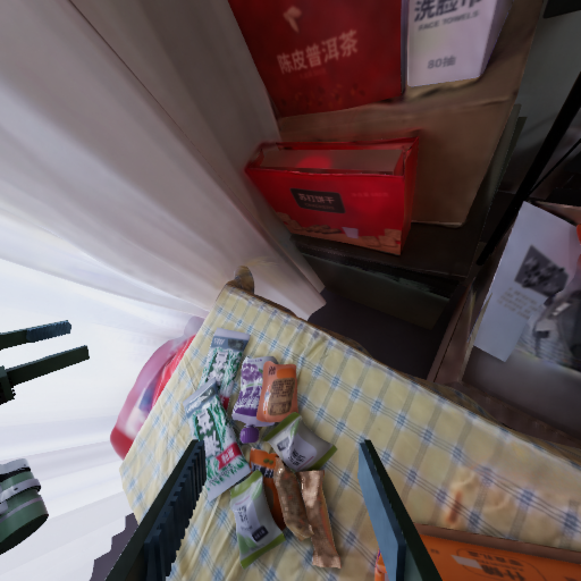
Please compute the straight-line distance between the spot at column 566, row 251 and the green seaweed packet at column 201, row 411. Report lengths in cm.
Answer: ~68.4 centimeters
Determine whether the gold snack packet at column 294, row 519 is positioned farther from the camera than the purple white jelly pouch at column 250, row 390. Yes or no?
Answer: no
For this image, is the camera closer to the large carton at column 456, row 151 or not, when compared with the red cracker package at column 387, row 220? Yes or no?
Answer: yes
